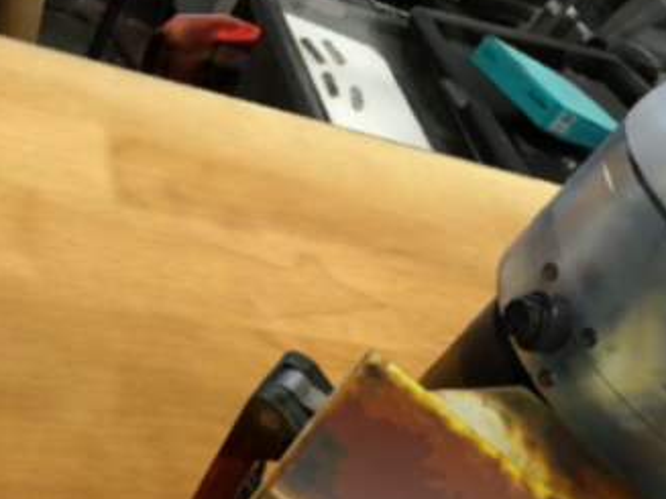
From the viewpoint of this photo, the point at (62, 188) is 21.1 inches away.
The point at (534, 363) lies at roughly 8.2 inches from the camera.
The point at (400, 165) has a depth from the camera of 29.7 inches.
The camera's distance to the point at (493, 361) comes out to 8.9 inches.
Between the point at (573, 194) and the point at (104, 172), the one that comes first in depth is the point at (573, 194).
